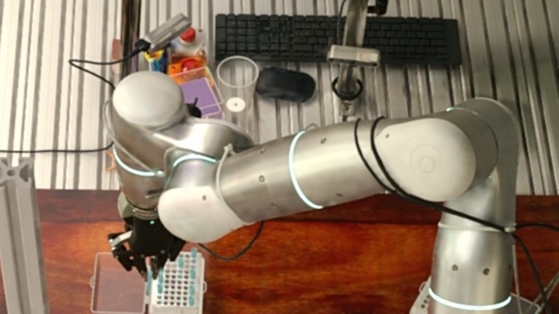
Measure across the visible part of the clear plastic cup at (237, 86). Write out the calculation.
Actual size ≈ 11.1 cm
Edge pixels: (237, 56), (237, 116)
Apparent size = 116 − 56 = 60 px
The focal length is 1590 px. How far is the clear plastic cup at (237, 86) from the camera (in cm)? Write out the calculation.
Depth = focal length × actual size / apparent size = 1590 × 11.1 / 60 = 294.1 cm
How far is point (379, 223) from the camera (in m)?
2.745
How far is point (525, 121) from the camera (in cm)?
287.6
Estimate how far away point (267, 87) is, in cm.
289.7
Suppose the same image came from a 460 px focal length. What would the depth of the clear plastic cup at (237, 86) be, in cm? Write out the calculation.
Depth = focal length × actual size / apparent size = 460 × 11.1 / 60 = 85.1 cm
